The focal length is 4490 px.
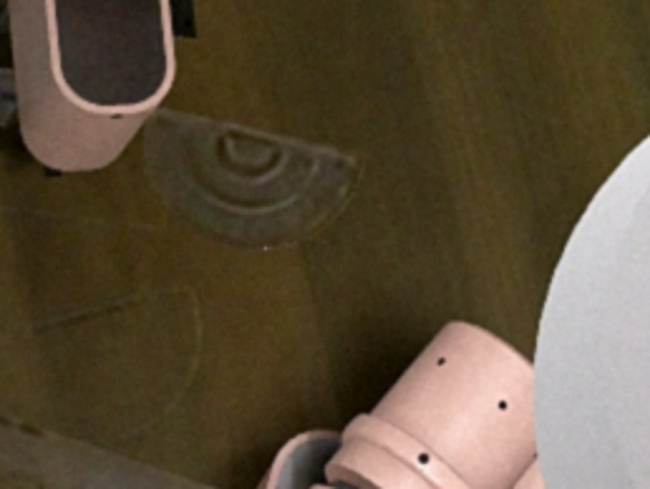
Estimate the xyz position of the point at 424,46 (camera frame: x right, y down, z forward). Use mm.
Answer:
(47, -93, 2120)

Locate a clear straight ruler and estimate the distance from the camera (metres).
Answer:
(46, 460), 2.057 metres

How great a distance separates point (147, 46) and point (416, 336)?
0.252m

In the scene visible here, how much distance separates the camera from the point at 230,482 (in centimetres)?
205.9

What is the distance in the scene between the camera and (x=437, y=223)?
209.6 cm

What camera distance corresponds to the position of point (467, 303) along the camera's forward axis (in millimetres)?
2086

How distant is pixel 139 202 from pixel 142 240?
1.8cm

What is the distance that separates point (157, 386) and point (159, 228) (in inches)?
3.01

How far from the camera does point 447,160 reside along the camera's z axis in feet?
6.907

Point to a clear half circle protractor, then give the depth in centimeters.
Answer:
[225,205], 209.3 centimeters

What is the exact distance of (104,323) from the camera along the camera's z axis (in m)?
2.078

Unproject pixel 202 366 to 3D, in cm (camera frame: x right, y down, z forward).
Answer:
(-5.6, 5.6, 207.4)

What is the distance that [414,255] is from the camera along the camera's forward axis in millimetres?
2092

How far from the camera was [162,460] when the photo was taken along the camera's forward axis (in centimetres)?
206.1

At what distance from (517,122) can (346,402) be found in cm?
15.8

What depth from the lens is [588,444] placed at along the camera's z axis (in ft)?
2.638
